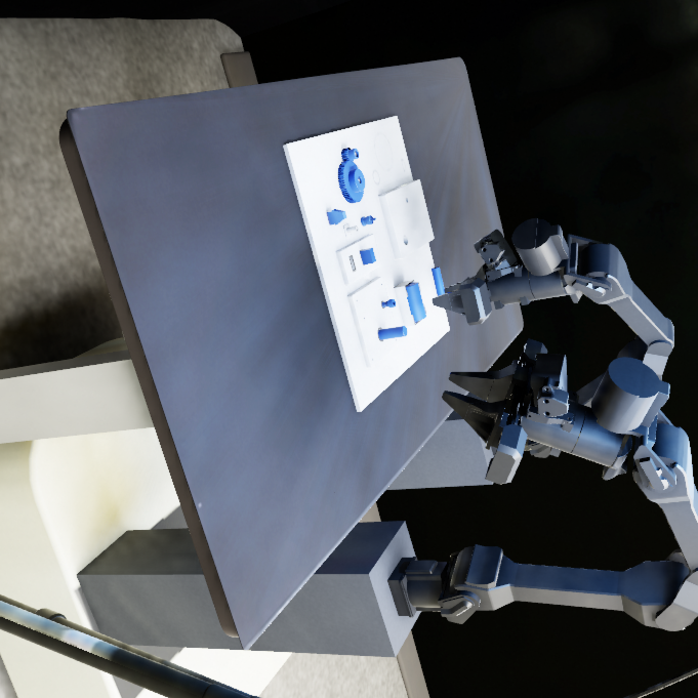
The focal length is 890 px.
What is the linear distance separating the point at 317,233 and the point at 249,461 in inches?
13.82

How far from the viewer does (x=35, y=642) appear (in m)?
0.870

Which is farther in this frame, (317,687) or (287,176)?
(317,687)

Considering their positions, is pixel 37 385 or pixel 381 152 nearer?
pixel 37 385

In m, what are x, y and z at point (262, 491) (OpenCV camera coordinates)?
(-0.101, 0.167, 1.044)

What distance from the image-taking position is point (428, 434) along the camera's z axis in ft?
4.812

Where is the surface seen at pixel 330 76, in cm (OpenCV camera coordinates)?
(-2.7, -40.6, 131.9)

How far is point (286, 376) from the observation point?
1.117 meters

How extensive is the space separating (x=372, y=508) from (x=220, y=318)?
2103 millimetres

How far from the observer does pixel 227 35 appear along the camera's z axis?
8.674ft

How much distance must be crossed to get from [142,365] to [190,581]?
60.2 centimetres

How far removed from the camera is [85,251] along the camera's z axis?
2038mm

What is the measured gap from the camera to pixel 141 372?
0.915 m

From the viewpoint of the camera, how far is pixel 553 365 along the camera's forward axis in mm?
954

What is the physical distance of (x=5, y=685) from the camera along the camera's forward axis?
5.638ft

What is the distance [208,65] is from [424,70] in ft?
3.566

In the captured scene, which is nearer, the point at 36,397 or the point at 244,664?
the point at 36,397
